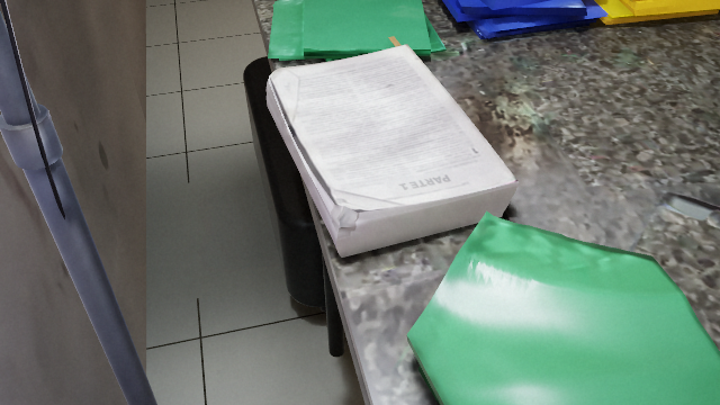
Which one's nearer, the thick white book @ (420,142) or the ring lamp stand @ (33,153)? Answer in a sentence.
The ring lamp stand is nearer.

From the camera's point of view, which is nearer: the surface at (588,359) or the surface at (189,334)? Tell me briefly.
Closer: the surface at (588,359)

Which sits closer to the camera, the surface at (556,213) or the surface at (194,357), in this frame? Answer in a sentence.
The surface at (556,213) is closer.

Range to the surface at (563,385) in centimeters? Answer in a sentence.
I'd say 33.4 cm.

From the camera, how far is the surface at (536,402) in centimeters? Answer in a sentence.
It's roughly 32.9 cm from the lens.

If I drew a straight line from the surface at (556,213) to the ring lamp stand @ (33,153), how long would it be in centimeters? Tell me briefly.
Close to 35.5 cm.

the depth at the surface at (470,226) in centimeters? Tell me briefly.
46.8 cm, roughly.

